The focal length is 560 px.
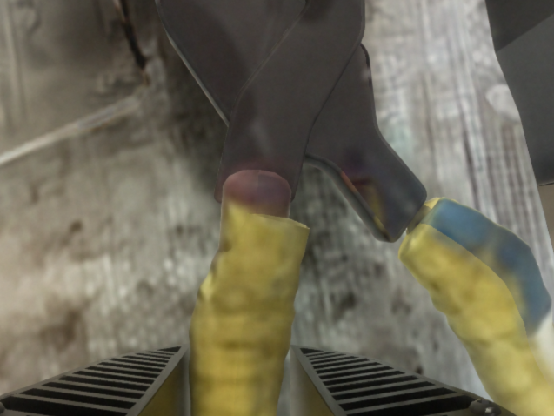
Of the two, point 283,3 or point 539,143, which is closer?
point 283,3

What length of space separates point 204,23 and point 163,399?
0.069 meters

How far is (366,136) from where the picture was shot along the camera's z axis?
0.356ft

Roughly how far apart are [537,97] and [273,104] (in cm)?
63.0

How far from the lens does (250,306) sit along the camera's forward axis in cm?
9.8

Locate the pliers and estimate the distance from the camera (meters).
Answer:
(265,69), 0.107 meters

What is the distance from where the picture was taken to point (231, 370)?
0.320 ft

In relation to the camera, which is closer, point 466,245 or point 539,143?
point 466,245

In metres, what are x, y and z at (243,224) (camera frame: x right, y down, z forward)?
(-0.006, 0.003, 0.101)

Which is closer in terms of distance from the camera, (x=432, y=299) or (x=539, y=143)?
(x=432, y=299)

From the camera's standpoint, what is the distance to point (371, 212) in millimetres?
108

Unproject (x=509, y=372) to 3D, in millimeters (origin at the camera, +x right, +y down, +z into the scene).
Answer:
(42, 30, 104)

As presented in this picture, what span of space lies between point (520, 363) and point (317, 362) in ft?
0.119

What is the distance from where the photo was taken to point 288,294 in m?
0.102

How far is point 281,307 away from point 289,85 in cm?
4.2

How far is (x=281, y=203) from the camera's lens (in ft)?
0.336

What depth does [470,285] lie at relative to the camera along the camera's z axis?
0.330ft

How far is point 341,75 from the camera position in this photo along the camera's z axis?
0.108 metres
